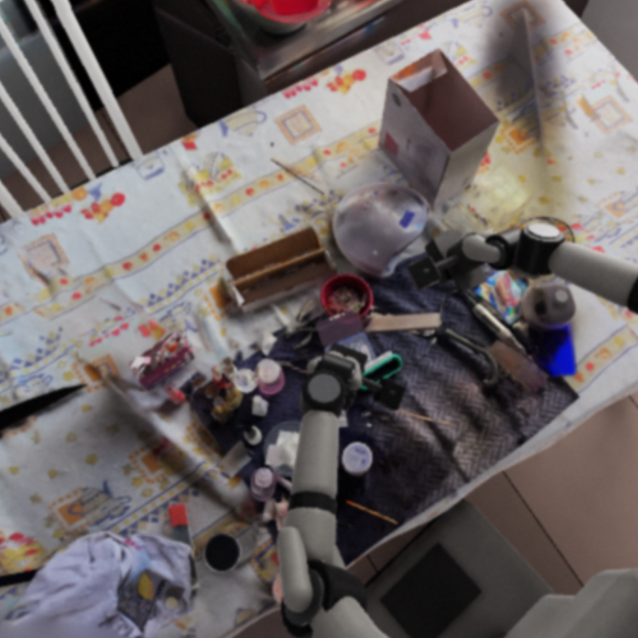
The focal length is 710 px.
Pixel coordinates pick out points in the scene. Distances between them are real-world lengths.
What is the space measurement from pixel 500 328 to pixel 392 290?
0.219 meters

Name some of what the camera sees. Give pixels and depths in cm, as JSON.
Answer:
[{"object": "translucent rounded dome", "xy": [372, 233], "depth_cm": 134.3}, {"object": "open long cardboard box", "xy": [322, 266], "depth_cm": 141.6}]

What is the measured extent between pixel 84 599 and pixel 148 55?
6.166 ft

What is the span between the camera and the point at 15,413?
51.72 inches

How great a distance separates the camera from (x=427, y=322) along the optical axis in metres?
1.361

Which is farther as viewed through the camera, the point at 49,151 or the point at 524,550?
the point at 49,151

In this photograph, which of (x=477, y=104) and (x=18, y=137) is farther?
(x=18, y=137)

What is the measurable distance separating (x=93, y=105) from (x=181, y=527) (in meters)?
1.717

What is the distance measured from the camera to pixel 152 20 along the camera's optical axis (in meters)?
2.329

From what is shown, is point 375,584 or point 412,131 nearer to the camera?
point 412,131

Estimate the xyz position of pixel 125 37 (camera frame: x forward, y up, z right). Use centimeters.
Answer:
(230.3, 92.7, -63.7)

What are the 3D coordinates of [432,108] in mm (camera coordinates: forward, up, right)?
(1473, 444, 239)

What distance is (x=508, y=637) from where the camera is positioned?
41.38 inches

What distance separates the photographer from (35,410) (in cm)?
131.5

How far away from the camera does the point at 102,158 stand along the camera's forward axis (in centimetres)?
240.0

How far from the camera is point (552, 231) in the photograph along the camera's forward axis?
1020 mm

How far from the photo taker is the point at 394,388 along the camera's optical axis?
1.162m

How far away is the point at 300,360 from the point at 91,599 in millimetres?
530
